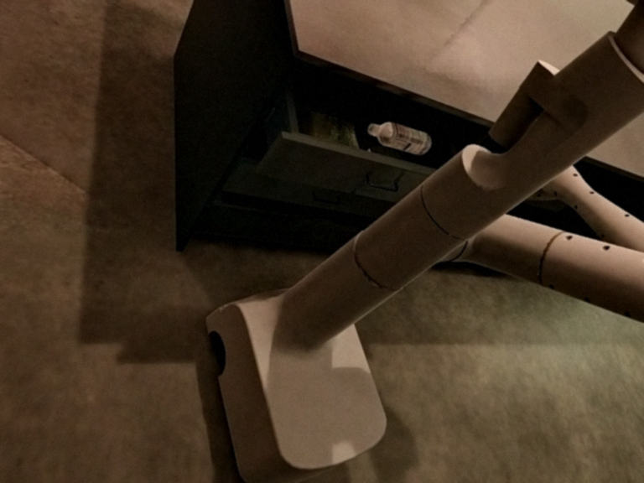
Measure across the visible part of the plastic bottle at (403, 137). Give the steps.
Real span ≈ 6.7 cm
Edge pixels: (400, 150), (406, 126)
Apparent span = sqrt((406 - 400)^2 + (150 - 126)^2) = 25 px
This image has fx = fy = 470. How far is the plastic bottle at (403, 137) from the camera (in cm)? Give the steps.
Depth = focal length * real span / apparent span = 470 * 6.7 / 25 = 126.0 cm
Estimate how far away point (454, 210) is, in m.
0.811
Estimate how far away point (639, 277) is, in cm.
74.4
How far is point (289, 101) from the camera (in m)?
1.060
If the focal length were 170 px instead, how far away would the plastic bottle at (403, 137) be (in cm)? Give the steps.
Depth = focal length * real span / apparent span = 170 * 6.7 / 25 = 45.6 cm
